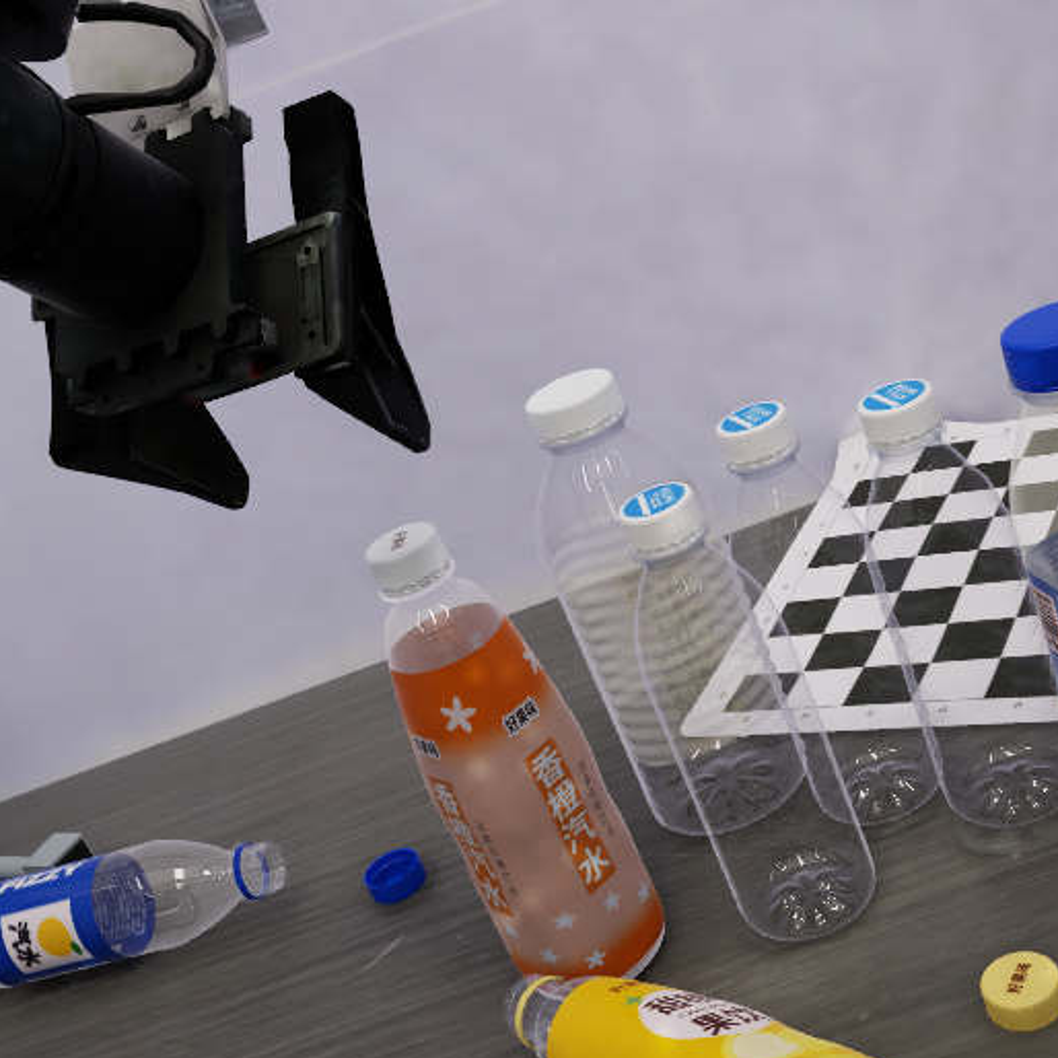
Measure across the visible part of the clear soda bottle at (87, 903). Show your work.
Physical span: about 5.6 cm
Endpoints: (77, 862), (103, 962)
Apparent span = sqrt((103 - 77)^2 + (962 - 862)^2) = 103 px
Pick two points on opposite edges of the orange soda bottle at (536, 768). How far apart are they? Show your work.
Physical span: about 6.9 cm
Endpoints: (440, 817), (588, 743)
Apparent span = sqrt((588 - 440)^2 + (817 - 743)^2) = 165 px
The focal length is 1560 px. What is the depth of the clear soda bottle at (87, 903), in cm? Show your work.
Distance = focal length * physical span / apparent span = 1560 * 5.6 / 103 = 84.8 cm
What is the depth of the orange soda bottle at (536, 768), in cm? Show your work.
Distance = focal length * physical span / apparent span = 1560 * 6.9 / 165 = 65.2 cm
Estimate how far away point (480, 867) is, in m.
0.656
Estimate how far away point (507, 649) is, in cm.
61.9
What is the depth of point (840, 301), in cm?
101.4
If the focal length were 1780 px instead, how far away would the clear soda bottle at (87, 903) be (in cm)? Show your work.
Distance = focal length * physical span / apparent span = 1780 * 5.6 / 103 = 96.8 cm
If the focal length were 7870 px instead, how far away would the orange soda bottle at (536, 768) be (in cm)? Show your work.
Distance = focal length * physical span / apparent span = 7870 * 6.9 / 165 = 329.1 cm
